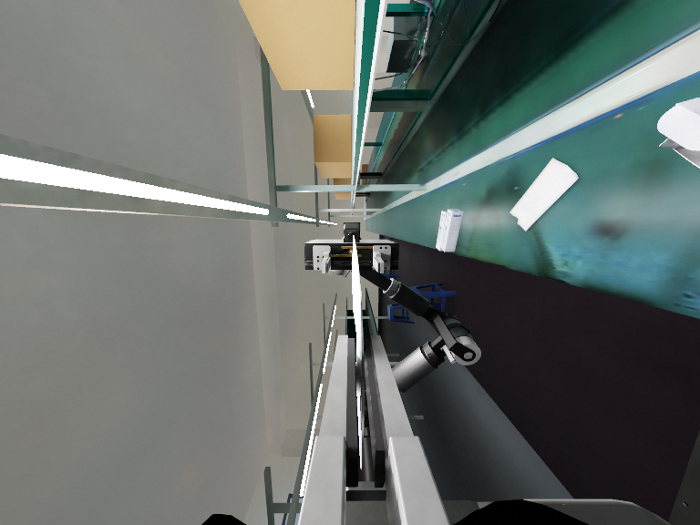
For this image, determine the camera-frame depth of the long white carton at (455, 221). 0.900m
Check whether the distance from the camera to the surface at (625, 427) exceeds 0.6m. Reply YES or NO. YES
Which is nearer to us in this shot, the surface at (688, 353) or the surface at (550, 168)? the surface at (550, 168)
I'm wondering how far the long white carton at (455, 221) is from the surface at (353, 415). 0.968m
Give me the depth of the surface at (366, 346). 0.088m
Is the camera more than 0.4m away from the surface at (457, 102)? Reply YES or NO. YES
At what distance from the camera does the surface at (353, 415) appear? 0.059m
